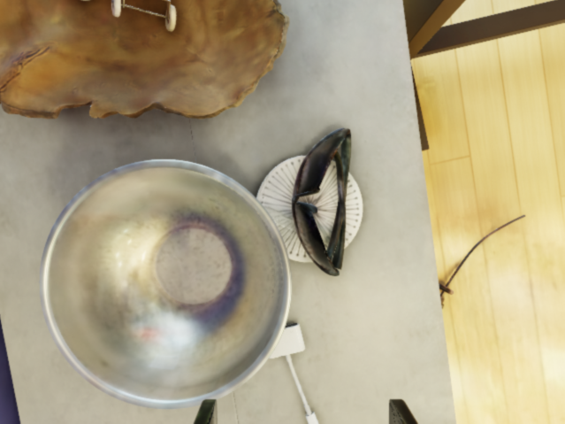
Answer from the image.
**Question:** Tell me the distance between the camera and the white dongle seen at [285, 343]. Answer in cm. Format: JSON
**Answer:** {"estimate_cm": 32.1}

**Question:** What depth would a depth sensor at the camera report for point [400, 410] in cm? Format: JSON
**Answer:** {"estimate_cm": 15.0}

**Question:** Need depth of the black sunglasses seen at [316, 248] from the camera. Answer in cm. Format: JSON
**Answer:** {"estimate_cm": 28.7}

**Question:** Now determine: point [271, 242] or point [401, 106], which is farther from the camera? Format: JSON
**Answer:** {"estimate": "point [401, 106]"}

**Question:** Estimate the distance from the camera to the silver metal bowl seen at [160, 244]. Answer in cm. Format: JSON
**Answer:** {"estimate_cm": 32.4}

